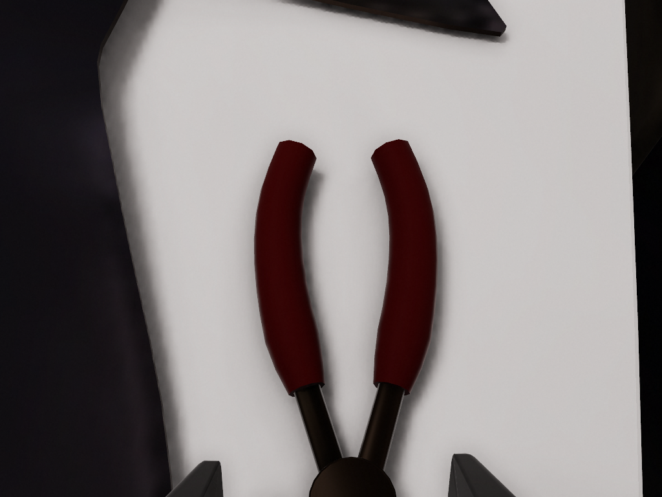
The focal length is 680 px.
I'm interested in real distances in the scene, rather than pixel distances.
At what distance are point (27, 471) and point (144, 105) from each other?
0.276ft

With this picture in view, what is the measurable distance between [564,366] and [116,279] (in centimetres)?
8.8

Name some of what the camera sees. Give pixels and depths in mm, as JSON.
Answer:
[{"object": "red handled pliers", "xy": [417, 261], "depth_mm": 132}]

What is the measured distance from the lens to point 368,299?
0.139 m

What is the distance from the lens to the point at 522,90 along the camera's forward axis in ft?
0.535

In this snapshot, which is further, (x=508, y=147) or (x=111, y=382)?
(x=508, y=147)

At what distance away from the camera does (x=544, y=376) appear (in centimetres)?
13.2

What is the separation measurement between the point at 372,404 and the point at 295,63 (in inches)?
3.33

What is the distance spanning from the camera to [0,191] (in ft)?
0.443

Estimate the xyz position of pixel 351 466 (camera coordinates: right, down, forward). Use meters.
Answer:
(0.003, 0.037, 0.117)

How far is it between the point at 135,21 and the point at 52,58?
1.16 inches

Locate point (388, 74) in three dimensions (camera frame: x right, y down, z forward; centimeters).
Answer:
(1.4, -4.2, 16.5)

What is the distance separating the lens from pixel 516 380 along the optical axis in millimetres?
132

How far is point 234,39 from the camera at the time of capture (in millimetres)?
170

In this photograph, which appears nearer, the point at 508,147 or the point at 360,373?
the point at 360,373

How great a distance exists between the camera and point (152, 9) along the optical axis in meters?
0.174

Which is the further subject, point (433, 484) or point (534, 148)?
point (534, 148)

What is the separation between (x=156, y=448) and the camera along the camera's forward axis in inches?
4.71
